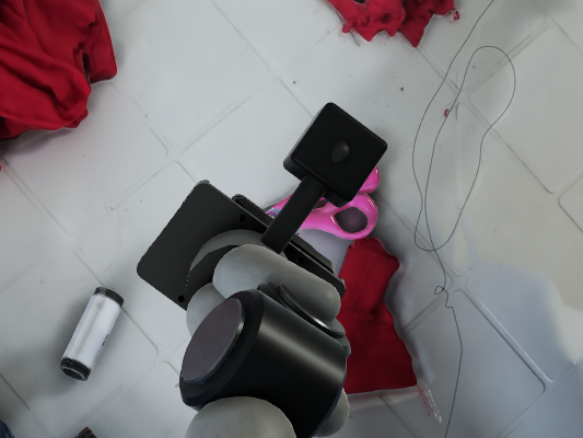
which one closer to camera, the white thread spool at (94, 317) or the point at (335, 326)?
The point at (335, 326)

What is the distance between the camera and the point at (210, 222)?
Roughly 109.6 cm

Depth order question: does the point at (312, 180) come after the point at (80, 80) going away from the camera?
Nope

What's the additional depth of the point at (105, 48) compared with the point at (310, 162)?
Roughly 22.6 cm

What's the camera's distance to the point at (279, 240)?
Roughly 107.3 cm

